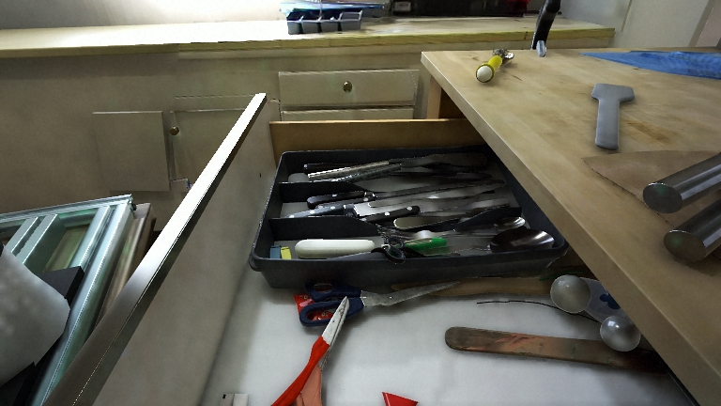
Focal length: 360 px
**Question:** Distance of the white rounded utensil handle @ <328, 249> from the lens? Round it.
**Answer:** About 49 centimetres from the camera.

**Question:** Which is further off, the wooden utensil @ <494, 286> or the spot at pixel <193, 368>?
**Answer:** The wooden utensil @ <494, 286> sits farther back.

**Question:** How far apart, point to point, are the long flat brown utensil @ <477, 342> and the serving spoon @ <513, 240>? Round it.
**Answer:** Looks like 18 centimetres.

**Question:** What distance is the blue handled scissors @ <340, 289> from the camera at? Round it.
**Answer:** Roughly 45 centimetres from the viewpoint.

